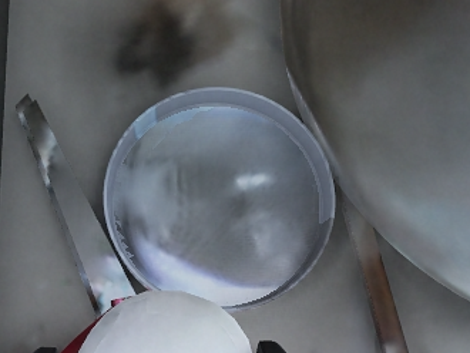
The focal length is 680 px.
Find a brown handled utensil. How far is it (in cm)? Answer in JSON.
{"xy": [372, 274], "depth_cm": 20.8}
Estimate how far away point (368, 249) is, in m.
0.210
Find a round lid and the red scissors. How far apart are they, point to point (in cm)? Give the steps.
Round lid: pixel (217, 235), depth ≈ 21.2 cm
Red scissors: pixel (74, 207), depth ≈ 20.9 cm
Difference across the image ≈ 4.5 cm
Depth difference = 21.2 − 20.9 = 0.3 cm
Straight-line distance = √(difference across the image² + depth difference²) = √(4.5² + 0.3²) = 4.5 cm
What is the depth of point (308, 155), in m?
0.219
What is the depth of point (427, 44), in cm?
15.2
